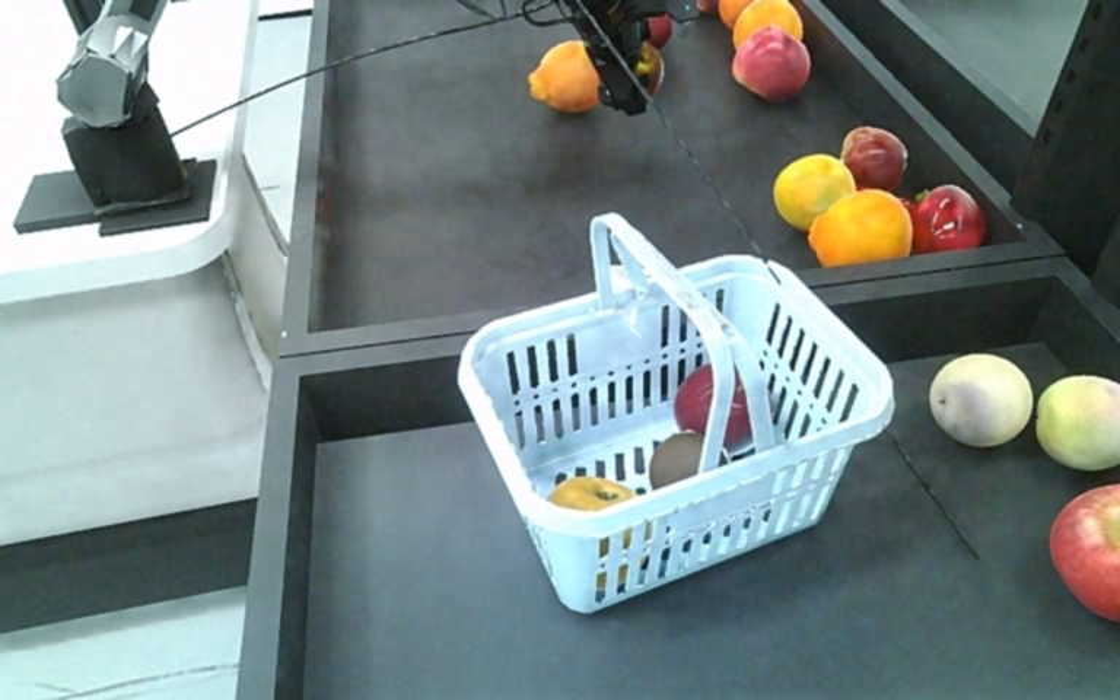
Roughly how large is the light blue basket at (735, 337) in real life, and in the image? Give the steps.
True span ~ 27.5 cm
Edge pixels: (597, 217), (753, 548)
Apparent span = sqrt((753 - 597)**2 + (548 - 217)**2) = 366 px
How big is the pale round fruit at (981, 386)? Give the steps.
True span ~ 7.6 cm
Edge pixels: (981, 354), (981, 445)
Apparent span = 445 - 354 = 91 px
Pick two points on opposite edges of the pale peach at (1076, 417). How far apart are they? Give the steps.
True span ~ 7.6 cm
Edge pixels: (1076, 376), (1076, 469)
Apparent span = 469 - 376 = 93 px
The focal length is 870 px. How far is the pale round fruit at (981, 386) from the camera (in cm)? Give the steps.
Depth = focal length * true span / apparent span = 870 * 7.6 / 91 = 72.7 cm
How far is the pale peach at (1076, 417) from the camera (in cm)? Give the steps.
Depth = focal length * true span / apparent span = 870 * 7.6 / 93 = 71.1 cm
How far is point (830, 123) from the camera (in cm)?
116.2
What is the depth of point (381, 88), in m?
1.269
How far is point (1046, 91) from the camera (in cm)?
118.4
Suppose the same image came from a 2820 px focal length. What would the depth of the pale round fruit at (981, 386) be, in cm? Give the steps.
Depth = focal length * true span / apparent span = 2820 * 7.6 / 91 = 235.5 cm
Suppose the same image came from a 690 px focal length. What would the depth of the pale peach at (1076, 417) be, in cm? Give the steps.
Depth = focal length * true span / apparent span = 690 * 7.6 / 93 = 56.4 cm
